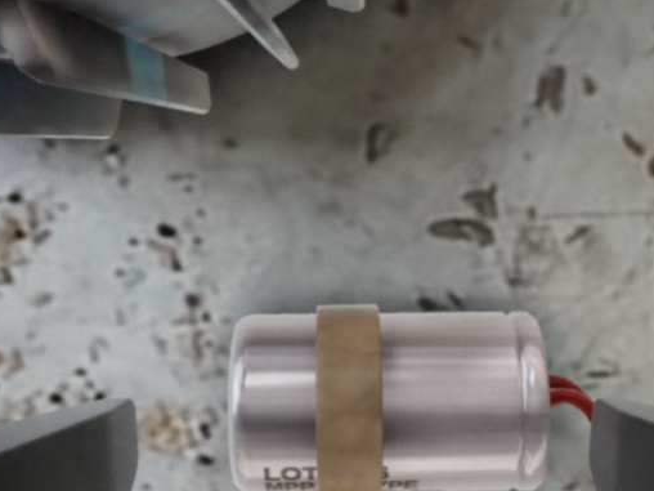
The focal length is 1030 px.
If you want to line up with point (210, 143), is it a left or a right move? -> Confirmed: left.
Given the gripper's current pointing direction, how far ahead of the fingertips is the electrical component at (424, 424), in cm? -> I'd say 0.9 cm.
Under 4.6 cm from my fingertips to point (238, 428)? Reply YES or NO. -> YES
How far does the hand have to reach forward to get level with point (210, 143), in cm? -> 4.6 cm in the pointing direction.
